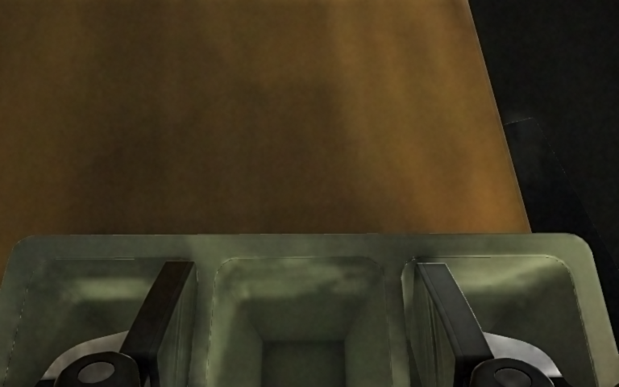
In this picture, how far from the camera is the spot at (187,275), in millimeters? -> 118 millimeters
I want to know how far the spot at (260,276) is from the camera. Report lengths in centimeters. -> 13.7 centimeters
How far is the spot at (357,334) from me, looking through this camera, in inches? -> 6.0 inches
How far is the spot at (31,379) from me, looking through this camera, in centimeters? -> 12.6 centimeters
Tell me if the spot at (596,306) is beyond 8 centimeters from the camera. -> yes
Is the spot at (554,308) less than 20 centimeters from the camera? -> yes
